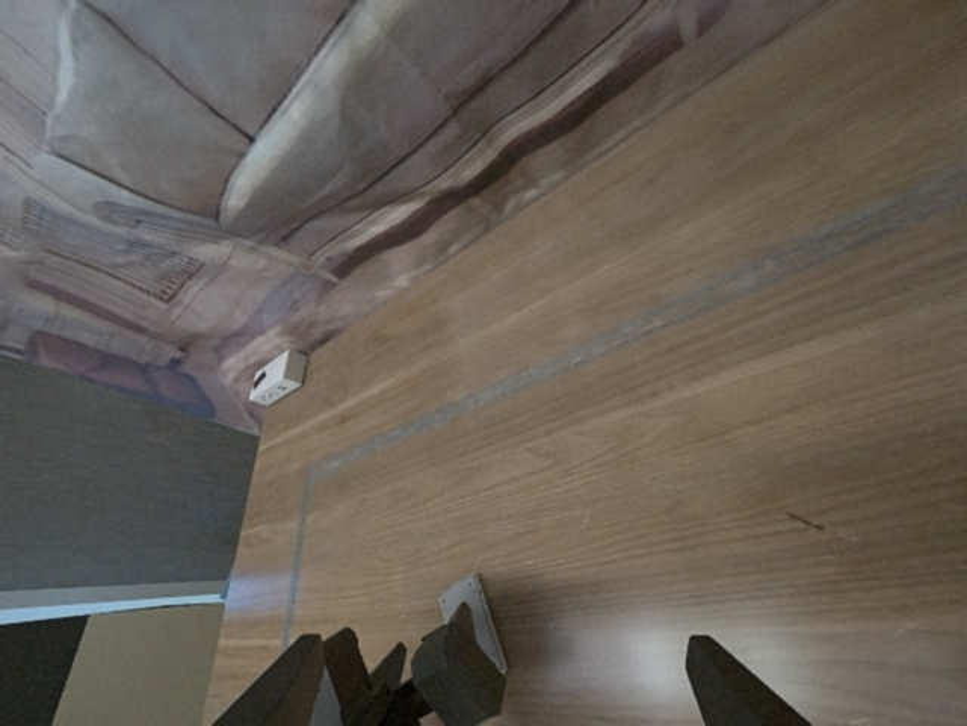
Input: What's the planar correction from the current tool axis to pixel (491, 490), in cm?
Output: right 0.5cm and down 16.1cm
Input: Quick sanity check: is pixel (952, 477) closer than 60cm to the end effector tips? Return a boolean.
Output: true
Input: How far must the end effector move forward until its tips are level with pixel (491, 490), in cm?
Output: around 31.9cm
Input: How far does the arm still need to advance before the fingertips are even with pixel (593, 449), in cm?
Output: around 28.0cm
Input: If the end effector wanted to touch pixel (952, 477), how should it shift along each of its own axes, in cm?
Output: right 28.3cm, down 4.0cm and forward 14.3cm
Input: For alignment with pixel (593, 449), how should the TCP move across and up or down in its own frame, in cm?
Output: right 10.3cm and down 9.1cm
